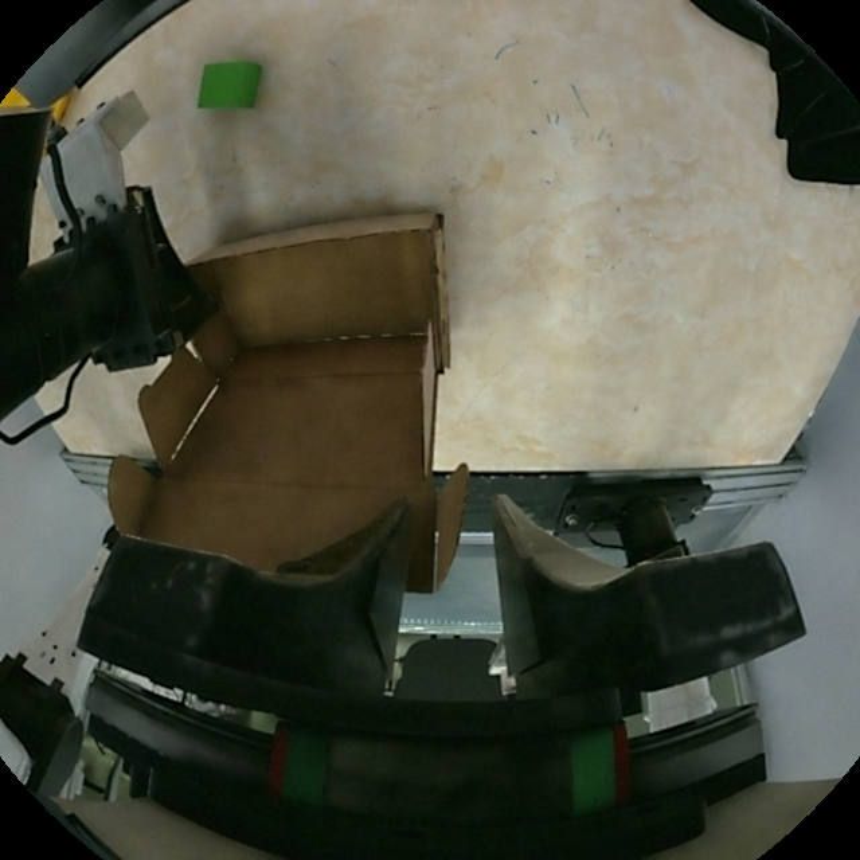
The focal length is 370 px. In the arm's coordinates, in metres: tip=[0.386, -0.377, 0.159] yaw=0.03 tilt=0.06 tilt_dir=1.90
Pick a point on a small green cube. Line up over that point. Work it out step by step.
Small green cube: pixel (243, 83)
Where the gripper would land: (453, 309)
Gap right in the picture ≈ -0.113 m
Gap up in the picture ≈ 0.183 m
Picture right, in the arm's axes = (cos(yaw), sin(yaw)) = (cos(0.03), sin(0.03)) = (1.000, 0.030)
Picture up, in the arm's axes = (-sin(yaw), cos(yaw)) = (-0.030, 1.000)
Move = gap right * picture right + gap up * picture up = -0.113 * (1.000, 0.030) + 0.183 * (-0.030, 1.000) = (-0.118, 0.180) m
New position = tip + move = (0.386, -0.377) + (-0.118, 0.180) = (0.268, -0.197) m
Length of the move = sqrt((-0.118)^2 + 0.180^2) = 0.215 m
Lined up before the move (within 0.02 m)? 0.215 >= 0.02, so no
